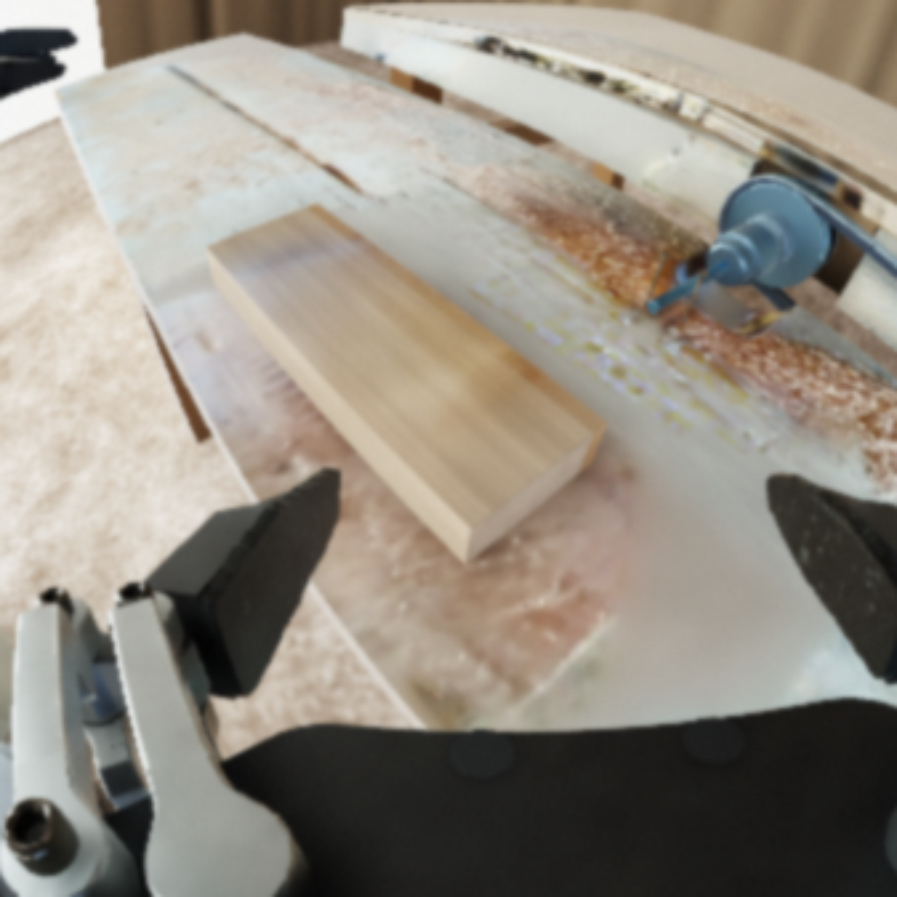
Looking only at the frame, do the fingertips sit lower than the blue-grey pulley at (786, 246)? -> Yes.
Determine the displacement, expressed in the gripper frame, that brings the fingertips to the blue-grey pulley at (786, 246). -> It's 8 inches to the right, 3 inches up and 12 inches forward.
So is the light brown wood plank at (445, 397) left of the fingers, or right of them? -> Left, judging by the image.
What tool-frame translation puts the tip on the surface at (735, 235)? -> 6 inches to the right, 3 inches up and 11 inches forward to get there.
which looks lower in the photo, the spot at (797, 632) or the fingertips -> In the photo, the spot at (797, 632) appears lower than the fingertips.
